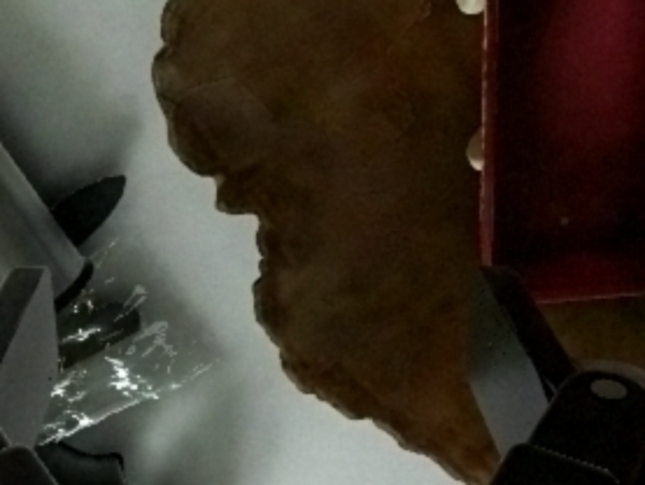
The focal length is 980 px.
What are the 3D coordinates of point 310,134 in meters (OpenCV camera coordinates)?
(-0.003, -0.028, 0.254)

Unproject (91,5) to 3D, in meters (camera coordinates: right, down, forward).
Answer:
(-0.066, -0.067, 0.270)

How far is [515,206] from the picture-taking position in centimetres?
25.4

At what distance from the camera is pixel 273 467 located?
36.8cm

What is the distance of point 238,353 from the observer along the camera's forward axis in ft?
1.112

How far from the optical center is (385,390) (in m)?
0.279

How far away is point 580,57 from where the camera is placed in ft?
0.776

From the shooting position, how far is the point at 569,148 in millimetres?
248

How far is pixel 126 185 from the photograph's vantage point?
302 mm

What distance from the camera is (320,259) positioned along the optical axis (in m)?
0.264
